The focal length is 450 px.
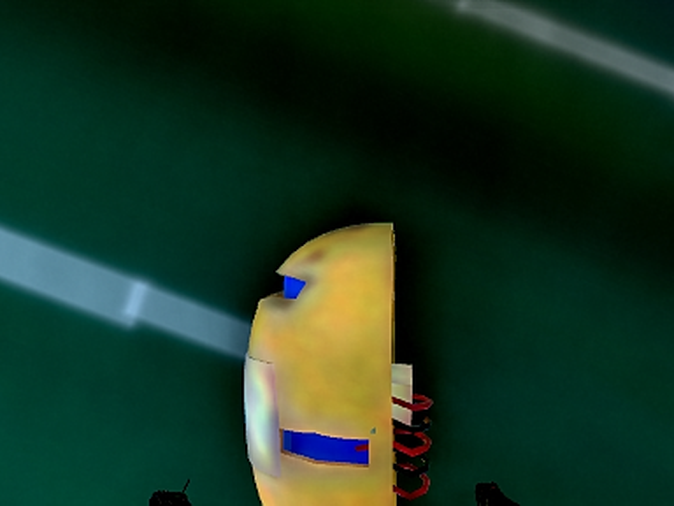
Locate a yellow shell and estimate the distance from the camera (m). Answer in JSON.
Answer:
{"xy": [336, 318], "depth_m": 0.094}

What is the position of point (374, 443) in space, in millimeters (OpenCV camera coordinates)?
(8, 41, 96)

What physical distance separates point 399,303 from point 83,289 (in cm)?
8.7

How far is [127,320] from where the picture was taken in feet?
0.404

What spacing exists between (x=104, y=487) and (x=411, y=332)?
97 mm

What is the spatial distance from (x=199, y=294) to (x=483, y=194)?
0.082 metres

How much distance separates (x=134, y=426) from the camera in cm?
12.5

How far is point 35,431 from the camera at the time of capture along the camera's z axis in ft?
0.409

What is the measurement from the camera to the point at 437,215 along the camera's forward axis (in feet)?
0.399

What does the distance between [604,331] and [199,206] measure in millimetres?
116

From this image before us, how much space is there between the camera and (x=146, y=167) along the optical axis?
0.396 feet

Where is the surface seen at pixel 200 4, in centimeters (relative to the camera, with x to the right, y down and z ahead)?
(-3.6, -6.6, 11.8)

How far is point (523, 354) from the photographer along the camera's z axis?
0.124 m

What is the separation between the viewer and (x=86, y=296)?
0.123 m

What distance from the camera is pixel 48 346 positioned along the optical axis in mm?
123
